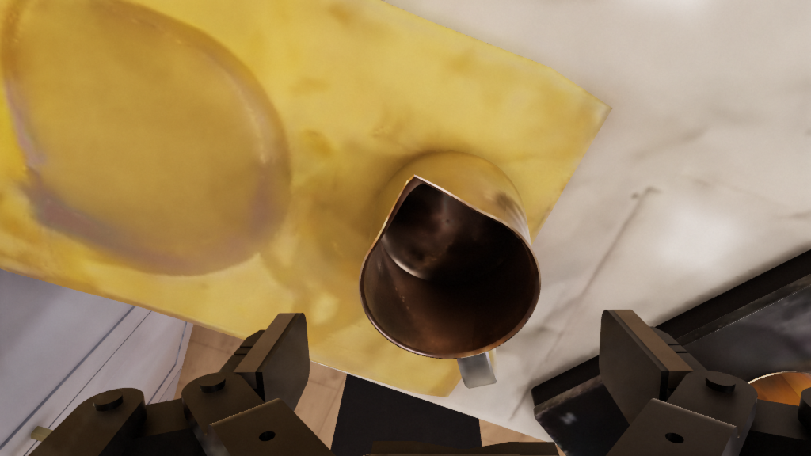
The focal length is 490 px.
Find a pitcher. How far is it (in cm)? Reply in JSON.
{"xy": [431, 226], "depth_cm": 25.7}
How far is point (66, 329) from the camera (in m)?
0.591
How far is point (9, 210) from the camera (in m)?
0.269
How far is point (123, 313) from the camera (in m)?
0.755
